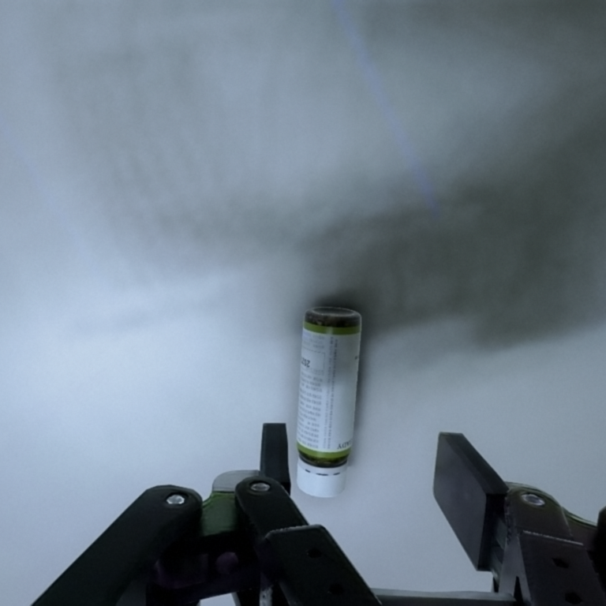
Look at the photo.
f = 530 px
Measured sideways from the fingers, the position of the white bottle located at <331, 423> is 3mm to the left.
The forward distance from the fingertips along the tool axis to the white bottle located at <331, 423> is 47mm.
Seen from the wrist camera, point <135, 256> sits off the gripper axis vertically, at 56mm up.
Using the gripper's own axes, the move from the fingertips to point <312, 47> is 11mm to the left, 140mm up and 71mm forward.
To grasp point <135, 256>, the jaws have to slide left.
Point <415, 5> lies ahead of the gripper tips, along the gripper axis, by 72mm.
